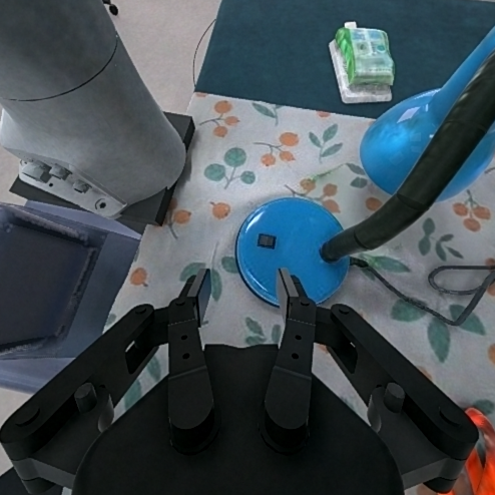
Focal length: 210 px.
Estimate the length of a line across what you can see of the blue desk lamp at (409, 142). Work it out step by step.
True size ≈ 10.8 cm
Endpoints: (386, 112), (451, 197)
Size in pixels = √((451 − 386)² + (197 − 112)²) = 107 px
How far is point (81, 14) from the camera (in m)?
0.13
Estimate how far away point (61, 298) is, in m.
0.37
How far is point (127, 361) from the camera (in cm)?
10.0
